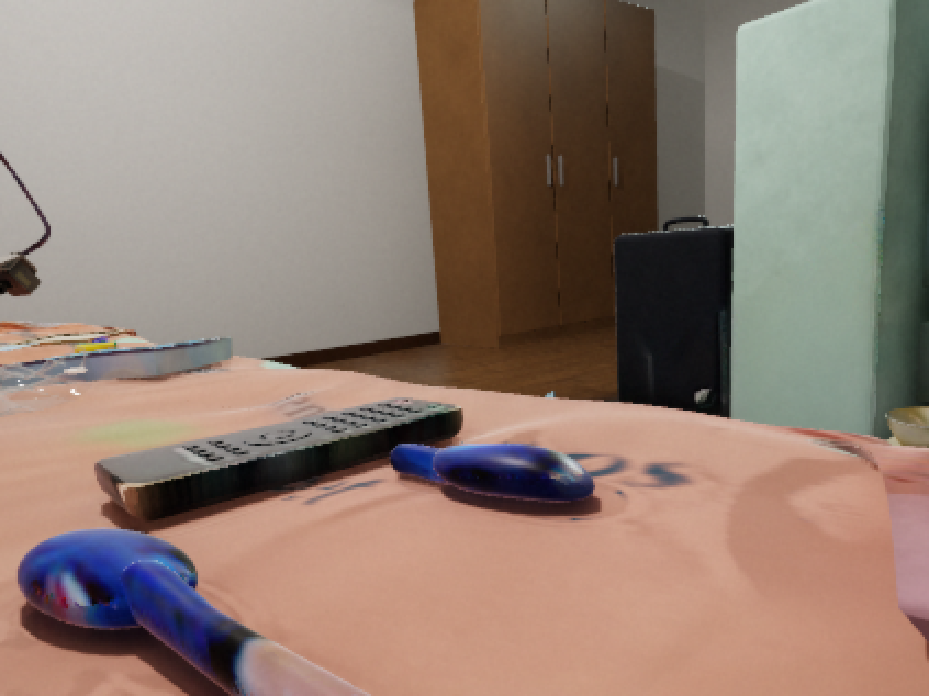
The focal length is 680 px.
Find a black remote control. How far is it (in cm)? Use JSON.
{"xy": [312, 442], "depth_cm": 30.6}
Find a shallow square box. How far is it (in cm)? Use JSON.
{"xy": [209, 348], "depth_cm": 73.7}
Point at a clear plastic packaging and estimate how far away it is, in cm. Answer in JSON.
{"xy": [69, 374], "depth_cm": 54.0}
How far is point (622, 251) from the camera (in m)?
2.091
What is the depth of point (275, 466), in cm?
29.0
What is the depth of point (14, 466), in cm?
35.3
